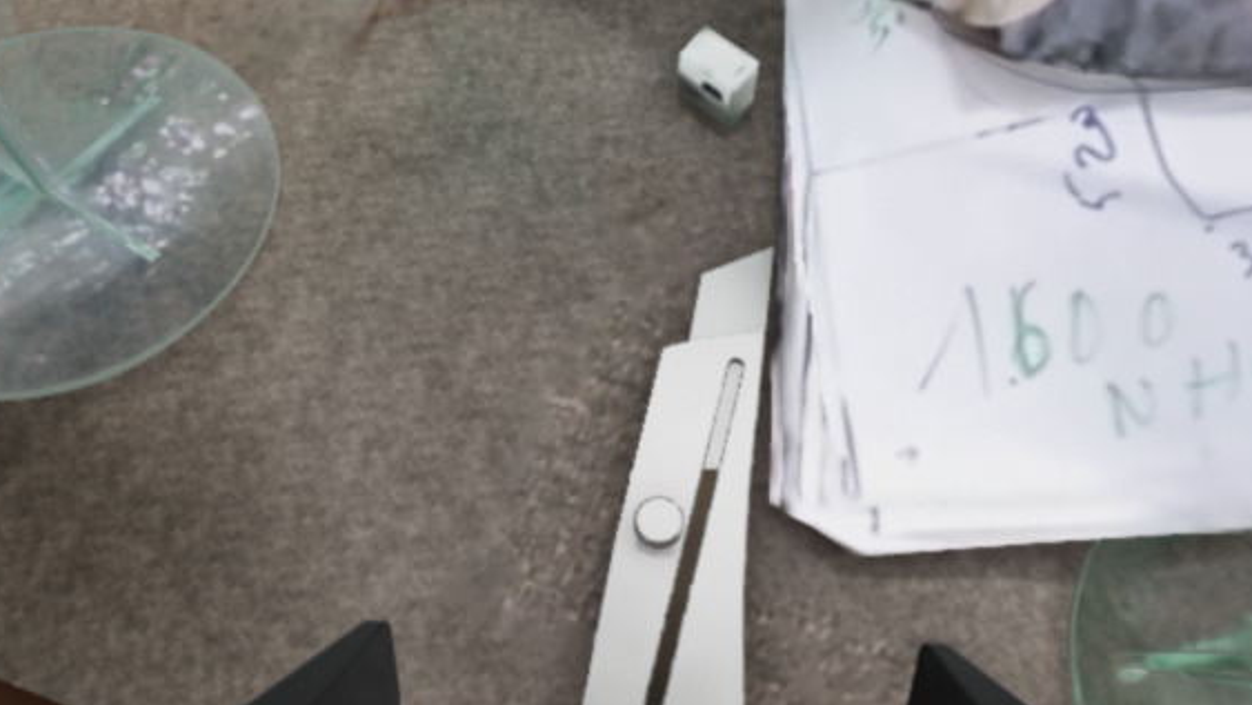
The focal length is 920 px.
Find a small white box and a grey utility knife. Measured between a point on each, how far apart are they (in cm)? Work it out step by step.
Small white box: pixel (728, 67), depth ≈ 30.5 cm
Grey utility knife: pixel (692, 503), depth ≈ 25.3 cm
Gap in the image plane ≈ 14.1 cm
Depth gap = 30.5 − 25.3 = 5.2 cm
Distance = √(gap in the image plane² + depth gap²) = √(14.1² + 5.2²) = 15.0 cm
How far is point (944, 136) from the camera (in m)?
0.266
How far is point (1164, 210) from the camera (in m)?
0.243
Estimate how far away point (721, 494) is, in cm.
25.4
